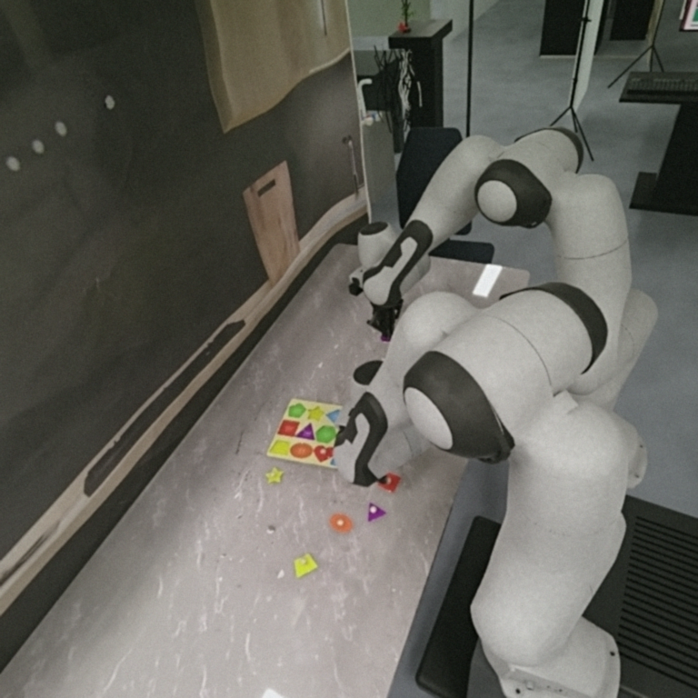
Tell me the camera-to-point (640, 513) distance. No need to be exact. 110cm from the camera.
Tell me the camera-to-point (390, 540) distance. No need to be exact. 104cm from the camera.
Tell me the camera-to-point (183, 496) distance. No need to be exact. 119cm from the camera.
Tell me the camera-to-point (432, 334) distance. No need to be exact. 53cm from the camera.
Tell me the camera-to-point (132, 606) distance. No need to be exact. 102cm from the camera.
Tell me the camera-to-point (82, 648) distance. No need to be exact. 98cm from the camera.
